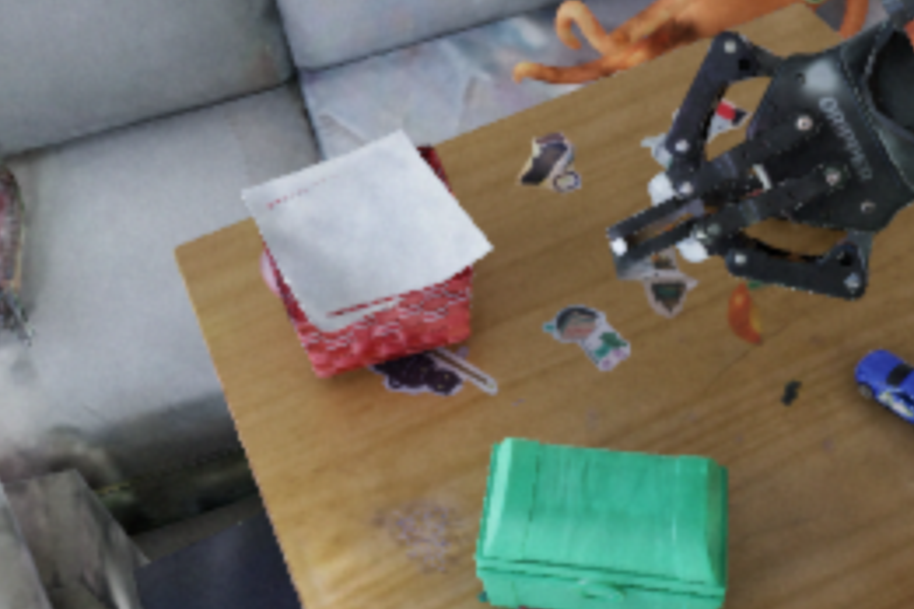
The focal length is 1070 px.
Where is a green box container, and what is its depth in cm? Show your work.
Position in the image: (677, 558)
Endpoints: (483, 516), (727, 548)
Apparent size = √((727 − 483)² + (548 − 516)²) = 246 px
True size ≈ 13.5 cm
Distance from the camera = focal length × true size / apparent size = 1070 × 13.5 / 246 = 58.7 cm
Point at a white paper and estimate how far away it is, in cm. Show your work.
Position in the image: (383, 201)
Endpoints: (279, 265), (444, 186)
Apparent size = √((444 − 279)² + (265 − 186)²) = 183 px
True size ≈ 12.6 cm
Distance from the camera = focal length × true size / apparent size = 1070 × 12.6 / 183 = 73.7 cm
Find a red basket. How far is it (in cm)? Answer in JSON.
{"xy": [439, 306], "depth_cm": 72.8}
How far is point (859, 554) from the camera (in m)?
0.65
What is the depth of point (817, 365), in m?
0.74
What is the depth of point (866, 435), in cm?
70.4
